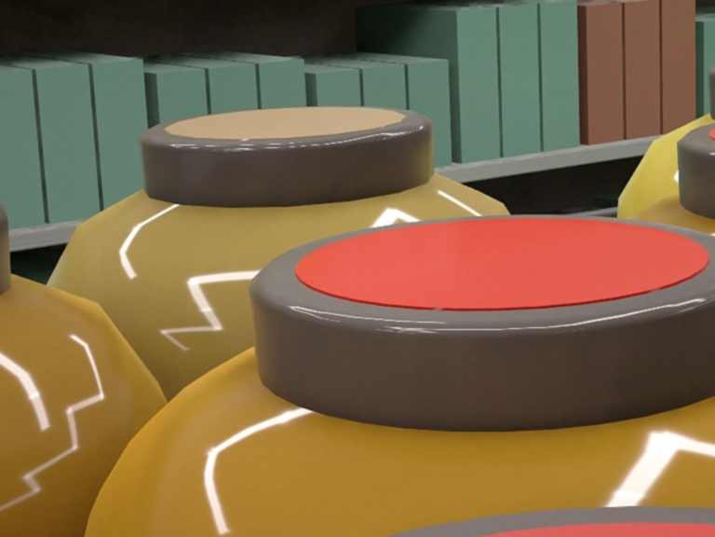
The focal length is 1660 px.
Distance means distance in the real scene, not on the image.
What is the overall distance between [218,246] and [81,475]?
0.09 metres

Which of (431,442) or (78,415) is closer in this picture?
(431,442)

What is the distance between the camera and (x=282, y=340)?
21.2 centimetres

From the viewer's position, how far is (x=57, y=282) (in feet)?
1.24

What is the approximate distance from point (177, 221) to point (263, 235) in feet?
0.07

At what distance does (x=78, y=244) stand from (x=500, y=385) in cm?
19.6

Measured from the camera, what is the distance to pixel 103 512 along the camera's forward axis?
0.22 meters

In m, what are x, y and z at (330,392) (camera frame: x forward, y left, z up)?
(0.206, 0.003, -0.015)

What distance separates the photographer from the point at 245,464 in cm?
20.4

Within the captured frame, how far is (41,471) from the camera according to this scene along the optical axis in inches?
10.07

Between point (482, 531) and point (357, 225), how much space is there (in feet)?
0.74

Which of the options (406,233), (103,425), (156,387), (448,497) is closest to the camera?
(448,497)

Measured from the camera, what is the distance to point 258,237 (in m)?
0.35

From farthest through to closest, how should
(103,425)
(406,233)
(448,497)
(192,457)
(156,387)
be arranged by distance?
(156,387), (103,425), (406,233), (192,457), (448,497)

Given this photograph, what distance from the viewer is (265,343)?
0.22 meters

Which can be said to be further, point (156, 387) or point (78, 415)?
point (156, 387)

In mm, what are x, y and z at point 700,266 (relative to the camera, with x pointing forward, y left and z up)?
(217, -45, 0)

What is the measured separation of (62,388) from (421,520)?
9.7 centimetres

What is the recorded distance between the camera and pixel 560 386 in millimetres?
196

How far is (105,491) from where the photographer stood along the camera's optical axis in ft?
0.75

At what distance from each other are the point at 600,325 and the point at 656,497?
2.1 centimetres

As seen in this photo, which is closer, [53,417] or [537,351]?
[537,351]

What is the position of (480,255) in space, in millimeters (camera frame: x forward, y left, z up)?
(230, -17, 2)
